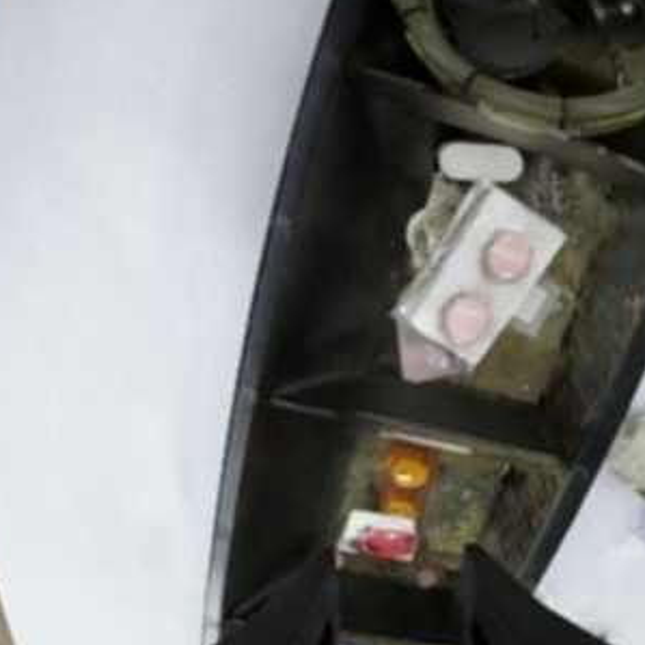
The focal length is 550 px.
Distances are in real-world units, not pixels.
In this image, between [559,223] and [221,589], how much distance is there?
0.410ft

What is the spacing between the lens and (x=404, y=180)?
0.126 meters

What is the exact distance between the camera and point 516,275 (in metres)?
0.121

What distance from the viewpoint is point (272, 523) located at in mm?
145

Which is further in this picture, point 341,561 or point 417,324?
point 341,561

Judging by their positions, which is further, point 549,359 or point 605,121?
point 549,359

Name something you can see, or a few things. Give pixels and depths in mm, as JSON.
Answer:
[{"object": "white blister strip", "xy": [464, 318], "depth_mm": 127}, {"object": "white pill", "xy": [456, 165], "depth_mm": 120}]

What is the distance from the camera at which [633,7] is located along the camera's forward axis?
88 mm

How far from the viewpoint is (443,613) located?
15.1 centimetres

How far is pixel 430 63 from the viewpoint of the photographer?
92 millimetres

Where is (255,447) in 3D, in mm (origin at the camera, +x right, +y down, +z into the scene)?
(-15, 28, 122)

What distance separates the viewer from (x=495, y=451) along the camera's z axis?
11.3 cm

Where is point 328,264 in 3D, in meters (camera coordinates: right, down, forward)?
(0.001, -0.013, 0.122)

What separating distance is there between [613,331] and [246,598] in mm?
121

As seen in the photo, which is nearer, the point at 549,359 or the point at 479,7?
the point at 479,7

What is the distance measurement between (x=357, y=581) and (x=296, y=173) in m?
0.124

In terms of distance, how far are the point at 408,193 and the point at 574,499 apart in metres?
0.081

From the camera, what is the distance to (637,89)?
78 mm
